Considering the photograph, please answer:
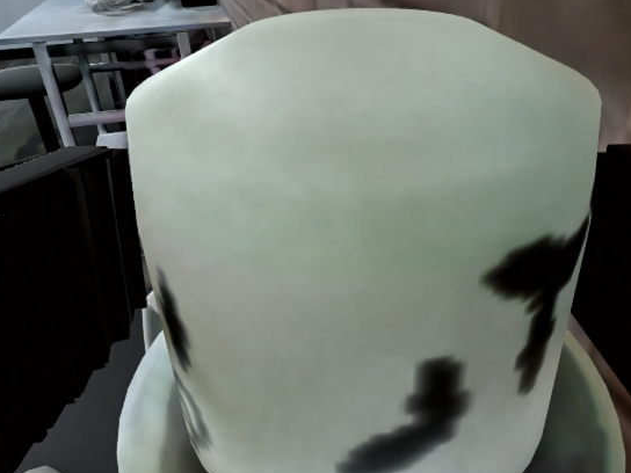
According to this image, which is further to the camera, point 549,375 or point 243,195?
point 549,375

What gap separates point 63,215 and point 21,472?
0.266 meters

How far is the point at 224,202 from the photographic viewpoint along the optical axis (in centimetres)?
4.8

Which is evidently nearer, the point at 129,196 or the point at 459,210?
the point at 459,210

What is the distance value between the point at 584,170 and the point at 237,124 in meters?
0.036

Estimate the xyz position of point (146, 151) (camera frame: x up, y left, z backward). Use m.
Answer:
(0.009, 0.017, -0.053)

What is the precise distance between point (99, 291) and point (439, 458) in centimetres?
5.1

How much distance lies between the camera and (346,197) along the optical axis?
0.142ft

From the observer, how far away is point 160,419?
0.294 feet

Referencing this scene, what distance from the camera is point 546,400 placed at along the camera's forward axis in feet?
0.236

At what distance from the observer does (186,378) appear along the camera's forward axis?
2.72 inches

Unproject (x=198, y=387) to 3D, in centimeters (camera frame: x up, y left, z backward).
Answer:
(-1.9, 1.5, -6.6)

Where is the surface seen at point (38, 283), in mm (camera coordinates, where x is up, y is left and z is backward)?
(-5, 32, -61)

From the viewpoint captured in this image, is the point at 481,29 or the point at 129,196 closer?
the point at 481,29

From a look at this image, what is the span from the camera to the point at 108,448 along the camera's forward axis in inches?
11.05

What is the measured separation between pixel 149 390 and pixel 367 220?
0.069 meters

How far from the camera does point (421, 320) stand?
4.9 cm

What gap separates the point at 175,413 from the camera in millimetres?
89

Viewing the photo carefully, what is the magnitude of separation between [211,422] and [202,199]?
0.034 metres

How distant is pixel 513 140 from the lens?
0.045 m
